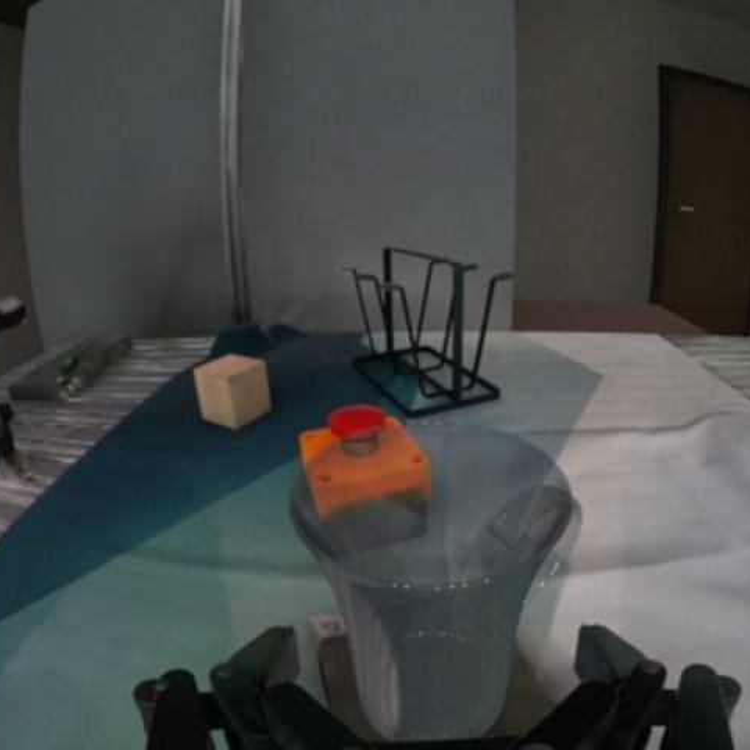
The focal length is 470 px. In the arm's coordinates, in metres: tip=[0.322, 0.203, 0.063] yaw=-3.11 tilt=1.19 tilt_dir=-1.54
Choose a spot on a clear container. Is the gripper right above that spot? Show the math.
Clear container: pixel (436, 555)
Going straight down, the gripper lands at: (436, 699)
Gap right in the image ≈ 0.000 m
Gap up in the image ≈ 0.042 m
Image right, in the arm's axes = (cos(yaw), sin(yaw)) = (cos(-3.11), sin(-3.11)) = (-1.000, -0.032)
Image up, in the arm's axes = (-sin(yaw), cos(yaw)) = (0.032, -1.000)
Move = gap right * image right + gap up * image up = 0.000 * (-1.000, -0.032) + 0.042 * (0.032, -1.000) = (0.001, -0.042) m
Target = tip + move = (0.322, 0.203) + (0.001, -0.042) = (0.323, 0.161) m
Length of the move = sqrt(0.001^2 + (-0.042)^2) = 0.042 m
Lined up (within 0.02 m)? 0.042 >= 0.02, so no
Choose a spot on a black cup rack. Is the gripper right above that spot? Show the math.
Black cup rack: pixel (457, 364)
Going straight down, the gripper lands at: (436, 699)
Gap right in the image ≈ 0.026 m
Gap up in the image ≈ 0.366 m
Image right, in the arm's axes = (cos(yaw), sin(yaw)) = (cos(-3.11), sin(-3.11)) = (-1.000, -0.032)
Image up, in the arm's axes = (-sin(yaw), cos(yaw)) = (0.032, -1.000)
Move = gap right * image right + gap up * image up = 0.026 * (-1.000, -0.032) + 0.366 * (0.032, -1.000) = (-0.014, -0.367) m
Target = tip + move = (0.322, 0.203) + (-0.014, -0.367) = (0.308, -0.164) m
Length of the move = sqrt((-0.014)^2 + (-0.367)^2) = 0.367 m
Lined up (within 0.02 m)? 0.367 >= 0.02, so no
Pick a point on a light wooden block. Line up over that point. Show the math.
Light wooden block: pixel (225, 386)
Going straight down, the gripper lands at: (436, 699)
Gap right in the image ≈ -0.218 m
Gap up in the image ≈ 0.312 m
Image right, in the arm's axes = (cos(yaw), sin(yaw)) = (cos(-3.11), sin(-3.11)) = (-1.000, -0.032)
Image up, in the arm's axes = (-sin(yaw), cos(yaw)) = (0.032, -1.000)
Move = gap right * image right + gap up * image up = -0.218 * (-1.000, -0.032) + 0.312 * (0.032, -1.000) = (0.228, -0.305) m
Target = tip + move = (0.322, 0.203) + (0.228, -0.305) = (0.550, -0.102) m
Length of the move = sqrt(0.228^2 + (-0.305)^2) = 0.381 m
Lined up before moving (within 0.02 m)? 0.381 >= 0.02, so no
